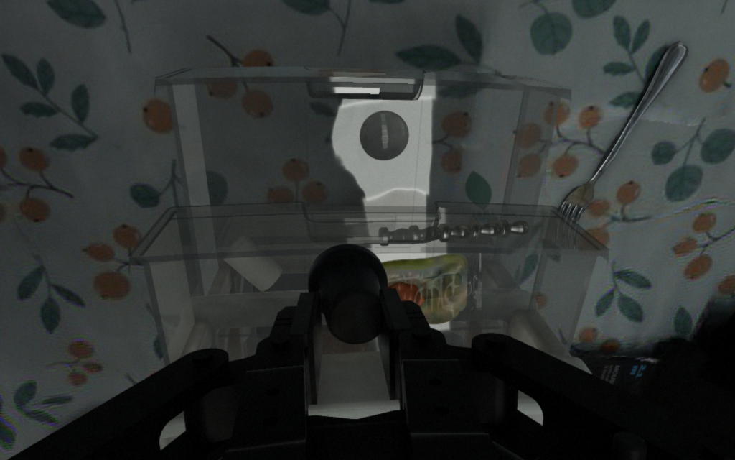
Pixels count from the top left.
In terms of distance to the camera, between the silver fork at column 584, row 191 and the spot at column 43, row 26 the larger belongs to the silver fork at column 584, row 191.
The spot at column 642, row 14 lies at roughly 12.9 inches from the camera.
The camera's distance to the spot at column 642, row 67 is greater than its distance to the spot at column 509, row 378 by 9.6 inches.
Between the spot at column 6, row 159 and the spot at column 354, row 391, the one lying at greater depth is the spot at column 6, row 159.
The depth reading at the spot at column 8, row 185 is 13.4 inches.
